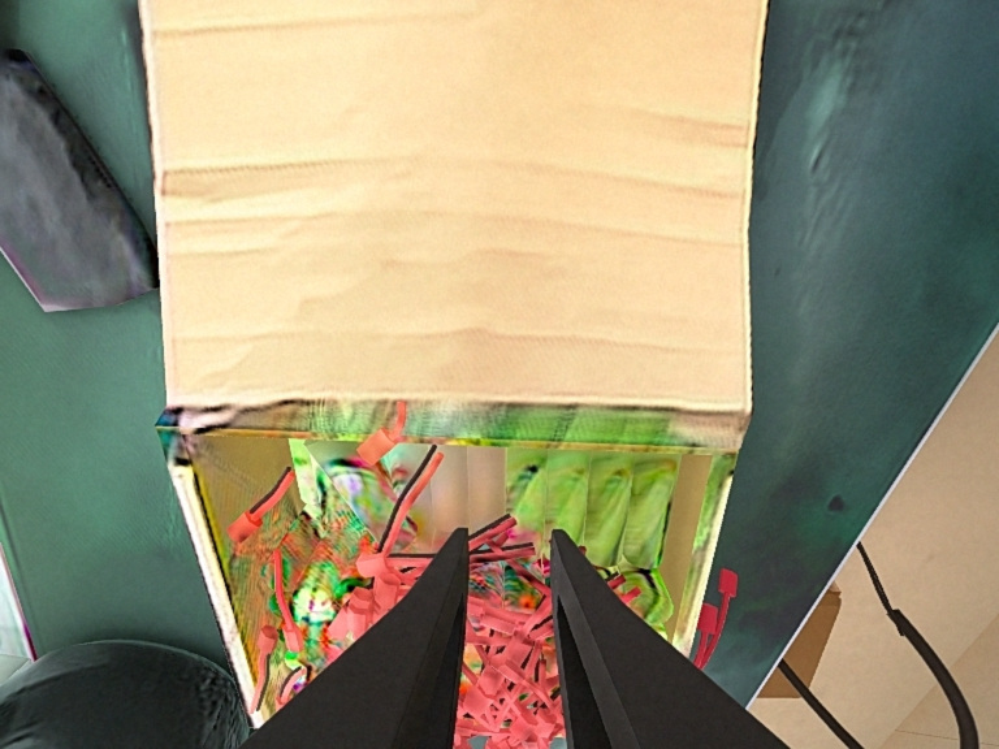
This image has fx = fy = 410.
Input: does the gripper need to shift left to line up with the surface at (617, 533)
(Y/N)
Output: N
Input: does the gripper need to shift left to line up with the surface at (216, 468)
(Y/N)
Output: Y
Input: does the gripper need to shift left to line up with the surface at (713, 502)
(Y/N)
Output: N
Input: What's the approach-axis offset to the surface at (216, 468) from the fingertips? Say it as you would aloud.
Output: Twenty-five millimetres
